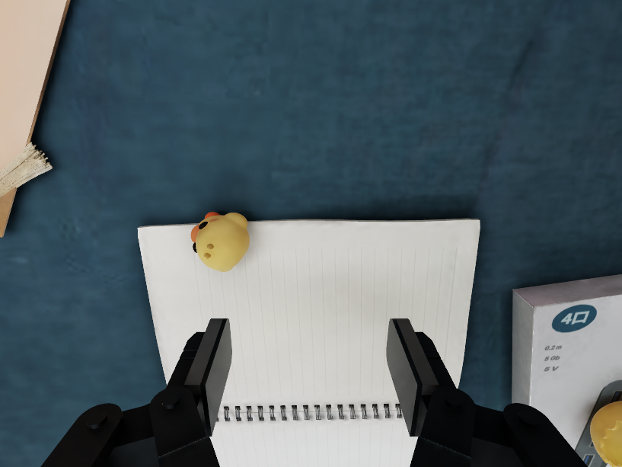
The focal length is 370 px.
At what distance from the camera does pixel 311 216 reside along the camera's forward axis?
0.228 metres

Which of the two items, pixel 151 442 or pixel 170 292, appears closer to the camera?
pixel 151 442

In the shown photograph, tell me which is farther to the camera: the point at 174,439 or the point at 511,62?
the point at 511,62

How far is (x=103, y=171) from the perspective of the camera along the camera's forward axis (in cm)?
21.9

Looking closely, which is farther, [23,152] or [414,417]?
[23,152]

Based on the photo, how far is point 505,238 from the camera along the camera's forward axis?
232 mm

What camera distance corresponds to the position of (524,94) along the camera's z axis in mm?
201

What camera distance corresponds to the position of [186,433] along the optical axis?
0.097 meters

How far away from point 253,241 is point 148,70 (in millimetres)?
112

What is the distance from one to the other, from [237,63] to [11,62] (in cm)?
12.0

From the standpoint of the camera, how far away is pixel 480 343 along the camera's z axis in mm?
261

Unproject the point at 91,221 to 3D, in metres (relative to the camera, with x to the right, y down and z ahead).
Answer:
(-0.138, -0.008, 0.231)

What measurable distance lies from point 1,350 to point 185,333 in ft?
0.480

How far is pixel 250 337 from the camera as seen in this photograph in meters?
0.248

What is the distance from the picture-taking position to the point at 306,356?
25.2cm

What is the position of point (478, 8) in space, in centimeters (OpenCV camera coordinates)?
(8.4, -11.3, 18.7)

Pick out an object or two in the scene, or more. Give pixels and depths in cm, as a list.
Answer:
- yellow toy chick [221,251]: 19.9 cm
- yellow toy eggshell [613,425]: 23.1 cm
